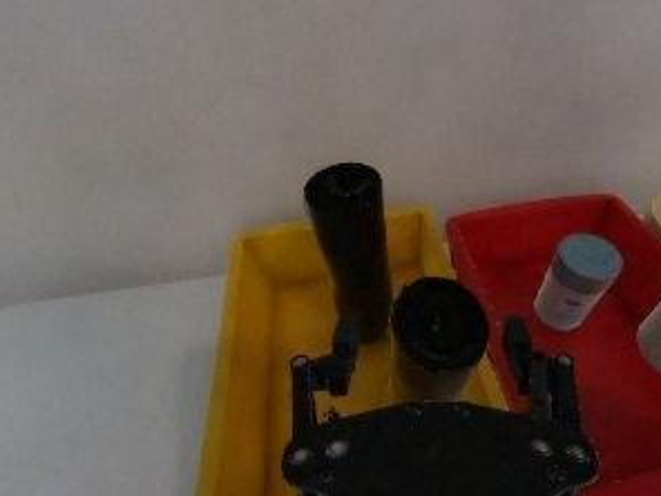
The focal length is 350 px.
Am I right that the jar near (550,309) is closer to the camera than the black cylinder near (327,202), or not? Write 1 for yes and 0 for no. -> 0
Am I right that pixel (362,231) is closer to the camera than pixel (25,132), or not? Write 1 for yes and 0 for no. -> 1
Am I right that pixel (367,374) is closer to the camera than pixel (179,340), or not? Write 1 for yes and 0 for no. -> 1
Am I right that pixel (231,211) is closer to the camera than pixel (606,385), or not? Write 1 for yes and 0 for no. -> 0
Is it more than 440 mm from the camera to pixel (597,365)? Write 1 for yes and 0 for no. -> 0
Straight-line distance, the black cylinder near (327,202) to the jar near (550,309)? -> Roughly 216 mm.
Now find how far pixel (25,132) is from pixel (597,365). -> Roughly 465 mm.
